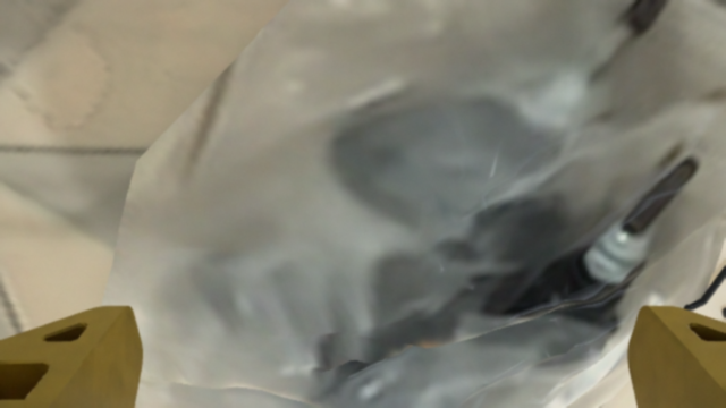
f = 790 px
Operator: Is pixel (x=665, y=26) less than 20 centimeters away from the gripper tips or not? Yes or no?
Robot: Yes
Operator: How big is the sideways gap from the hand to pixel (x=288, y=254), and which way? [cm]
Robot: 2.5 centimeters to the left
Operator: How far must the jaws travel forward to reach the level of pixel (x=185, y=356)? [cm]
Robot: About 8.1 centimeters
Operator: Where's pixel (x=185, y=356) relative to the claw, left or right?
Robot: Left
Operator: i need the depth for pixel (x=288, y=254)
[cm]
Robot: About 22.7 centimeters
